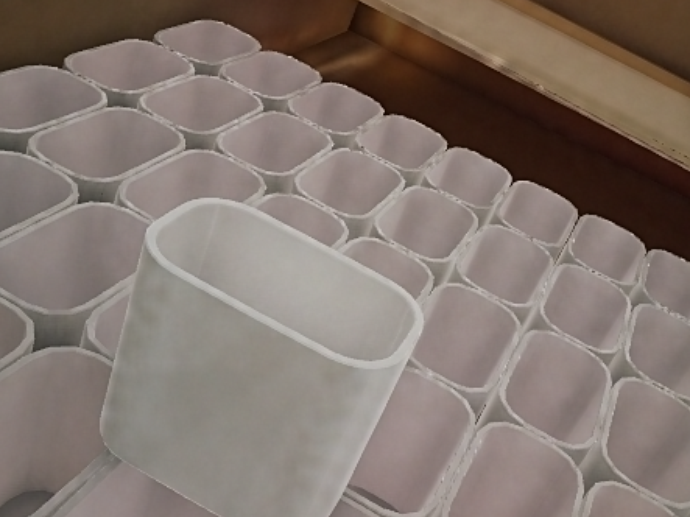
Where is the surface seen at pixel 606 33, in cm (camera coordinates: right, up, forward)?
(14.9, 12.8, 47.5)

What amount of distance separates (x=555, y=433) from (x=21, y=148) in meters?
0.169

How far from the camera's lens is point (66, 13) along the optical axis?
279 mm

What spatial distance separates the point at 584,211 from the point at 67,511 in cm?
33.2

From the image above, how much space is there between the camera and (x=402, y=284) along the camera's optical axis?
9.99 inches

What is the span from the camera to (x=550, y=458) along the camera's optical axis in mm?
200

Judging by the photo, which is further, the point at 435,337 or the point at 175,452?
the point at 435,337

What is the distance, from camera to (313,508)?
0.150m

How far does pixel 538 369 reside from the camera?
9.69 inches

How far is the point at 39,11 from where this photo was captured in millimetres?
267

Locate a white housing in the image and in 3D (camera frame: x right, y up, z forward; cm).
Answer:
[278, 69], at (-2.6, 7.6, 34.9)

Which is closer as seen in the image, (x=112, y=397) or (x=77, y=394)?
(x=112, y=397)

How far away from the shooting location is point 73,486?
5.98 inches

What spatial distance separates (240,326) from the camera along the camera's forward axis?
0.135 meters

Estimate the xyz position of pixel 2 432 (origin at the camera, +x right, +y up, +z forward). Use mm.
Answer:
(-66, -34, 177)

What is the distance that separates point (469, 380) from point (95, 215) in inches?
4.53

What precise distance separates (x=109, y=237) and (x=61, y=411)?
55mm
